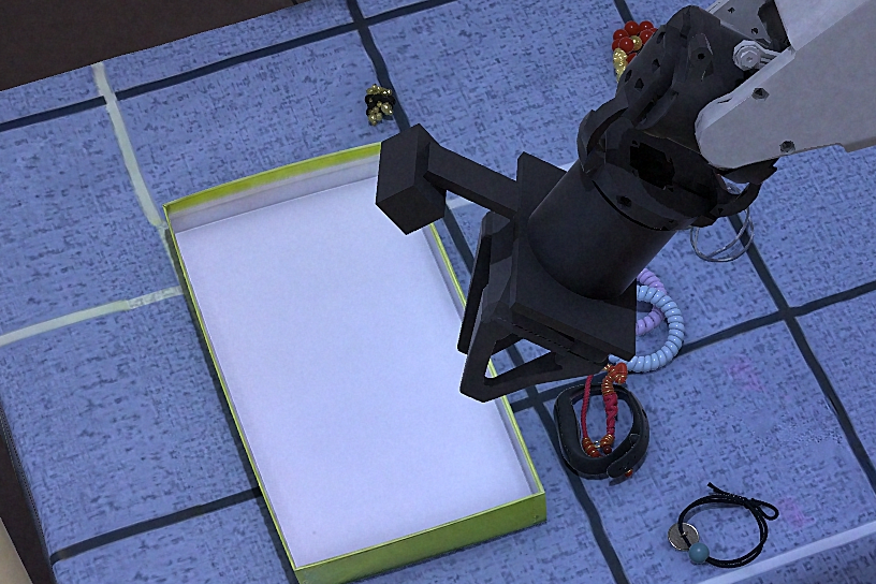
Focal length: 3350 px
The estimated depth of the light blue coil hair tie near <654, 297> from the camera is 2.06 m.
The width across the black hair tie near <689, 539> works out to 0.05 m.
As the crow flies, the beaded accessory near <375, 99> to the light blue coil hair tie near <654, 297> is 0.24 m.
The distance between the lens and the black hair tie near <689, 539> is 1.99 m.
